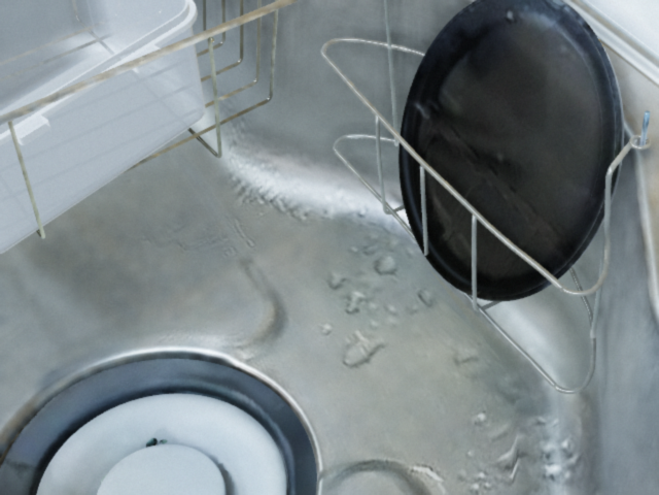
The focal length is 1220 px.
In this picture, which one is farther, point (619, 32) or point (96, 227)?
point (96, 227)

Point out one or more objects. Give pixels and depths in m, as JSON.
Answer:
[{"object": "small wire basket", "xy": [631, 142], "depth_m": 0.564}, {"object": "wire dish rack", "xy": [89, 84], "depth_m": 0.623}]

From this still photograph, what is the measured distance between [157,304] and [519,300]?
0.23 metres

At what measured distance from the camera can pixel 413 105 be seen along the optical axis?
0.69m

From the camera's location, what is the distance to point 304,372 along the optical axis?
2.378 ft

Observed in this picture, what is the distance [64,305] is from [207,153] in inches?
6.13

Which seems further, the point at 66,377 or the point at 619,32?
the point at 66,377

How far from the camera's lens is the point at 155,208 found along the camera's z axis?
2.693ft

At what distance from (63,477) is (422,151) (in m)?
0.28

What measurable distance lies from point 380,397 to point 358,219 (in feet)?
0.46

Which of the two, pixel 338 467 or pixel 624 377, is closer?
pixel 624 377

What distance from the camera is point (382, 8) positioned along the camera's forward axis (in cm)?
70.5

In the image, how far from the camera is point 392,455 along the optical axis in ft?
2.22

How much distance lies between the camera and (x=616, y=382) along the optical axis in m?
0.58

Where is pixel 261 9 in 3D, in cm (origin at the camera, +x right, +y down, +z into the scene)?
(-3.7, -12.8, 65.9)

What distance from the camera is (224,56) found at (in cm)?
83.4

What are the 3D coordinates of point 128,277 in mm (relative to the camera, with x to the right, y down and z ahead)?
(-129, 20, 782)

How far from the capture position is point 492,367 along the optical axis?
2.319 ft
